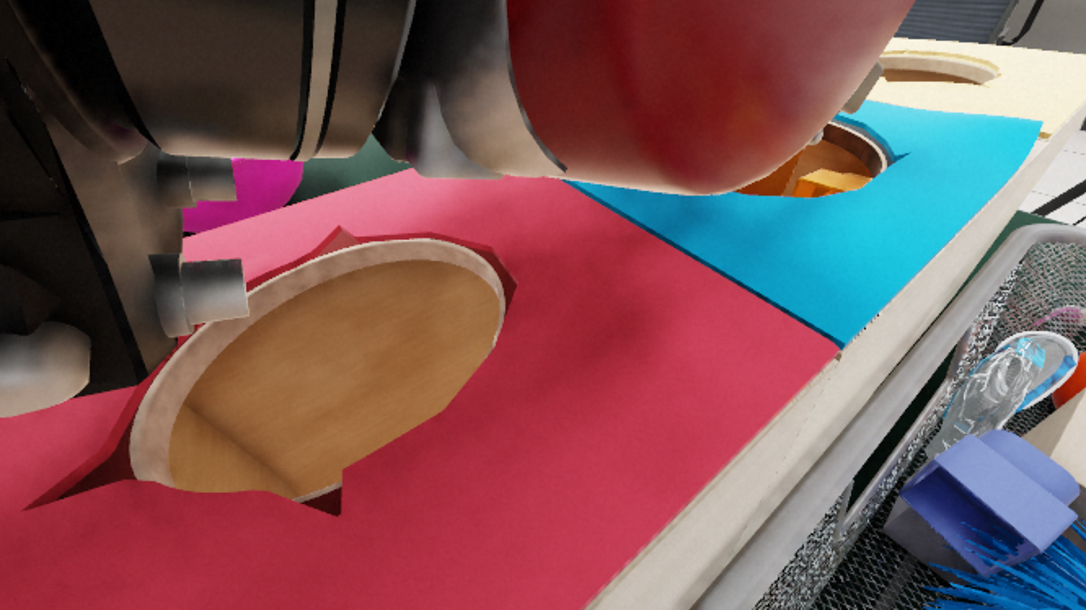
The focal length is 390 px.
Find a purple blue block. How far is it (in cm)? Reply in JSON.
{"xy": [984, 490], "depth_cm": 12.3}
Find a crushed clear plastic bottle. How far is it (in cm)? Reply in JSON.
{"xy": [974, 405], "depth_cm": 15.9}
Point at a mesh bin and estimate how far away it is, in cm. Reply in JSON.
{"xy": [796, 524], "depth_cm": 10.6}
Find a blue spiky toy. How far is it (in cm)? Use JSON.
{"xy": [1057, 589], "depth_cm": 11.4}
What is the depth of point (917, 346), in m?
0.15
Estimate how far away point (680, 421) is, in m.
0.05
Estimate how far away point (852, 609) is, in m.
0.15
